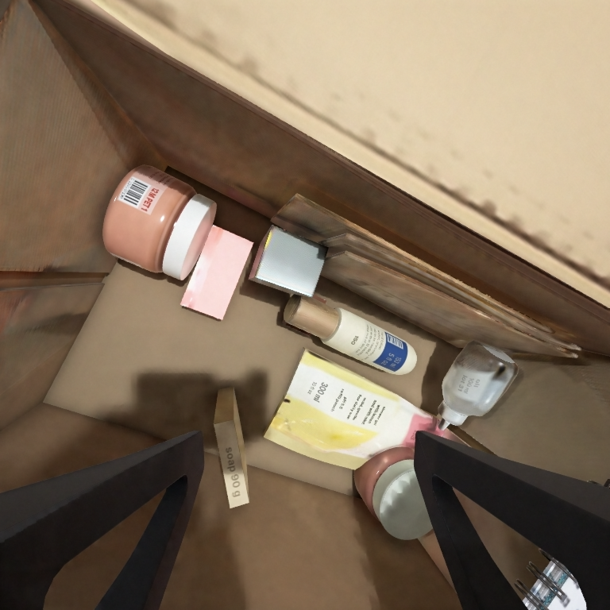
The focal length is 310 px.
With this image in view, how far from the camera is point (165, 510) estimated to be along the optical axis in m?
0.085

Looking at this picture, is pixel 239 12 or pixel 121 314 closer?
pixel 239 12

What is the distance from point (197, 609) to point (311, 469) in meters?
0.216

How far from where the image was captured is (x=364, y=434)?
373 millimetres

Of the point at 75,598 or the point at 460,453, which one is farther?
the point at 75,598

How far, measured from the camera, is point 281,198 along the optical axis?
0.867 ft

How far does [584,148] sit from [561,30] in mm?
59

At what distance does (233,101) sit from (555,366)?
379mm

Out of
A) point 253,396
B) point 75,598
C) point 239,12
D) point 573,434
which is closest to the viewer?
point 239,12

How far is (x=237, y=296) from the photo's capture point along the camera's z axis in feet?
1.188

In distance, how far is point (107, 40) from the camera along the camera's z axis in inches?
5.29

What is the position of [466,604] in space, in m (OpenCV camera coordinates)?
(0.038, 0.071, 0.073)

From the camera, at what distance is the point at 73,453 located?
0.905 feet

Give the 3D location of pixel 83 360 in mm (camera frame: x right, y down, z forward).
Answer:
(-238, 59, 330)

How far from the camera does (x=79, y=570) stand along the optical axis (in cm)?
18.9

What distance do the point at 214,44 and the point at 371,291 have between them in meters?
0.256

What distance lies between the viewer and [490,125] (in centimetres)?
15.8
